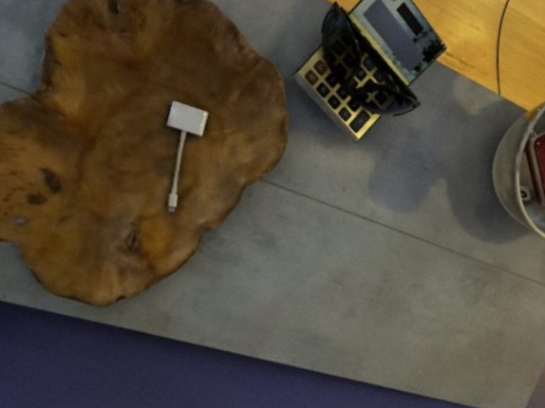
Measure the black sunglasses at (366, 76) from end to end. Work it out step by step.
Actual size ≈ 12.3 cm
Edges: (322, 23), (398, 115)
Size in the image = √((398 − 322)² + (115 − 23)²) = 119 px
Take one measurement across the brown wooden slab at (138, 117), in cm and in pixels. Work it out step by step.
Actual size ≈ 29.4 cm
Edges: (18, 249), (229, 20)
Size in the image = √((229 − 18)² + (249 − 20)²) = 311 px
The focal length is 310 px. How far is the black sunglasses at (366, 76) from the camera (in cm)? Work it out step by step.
Depth = focal length × actual size / size in the image = 310 × 12.3 / 119 = 32.0 cm
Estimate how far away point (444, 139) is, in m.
0.42
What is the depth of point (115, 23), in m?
0.28
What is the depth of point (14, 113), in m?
0.28
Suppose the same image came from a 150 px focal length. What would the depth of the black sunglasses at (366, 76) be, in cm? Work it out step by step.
Depth = focal length × actual size / size in the image = 150 × 12.3 / 119 = 15.5 cm
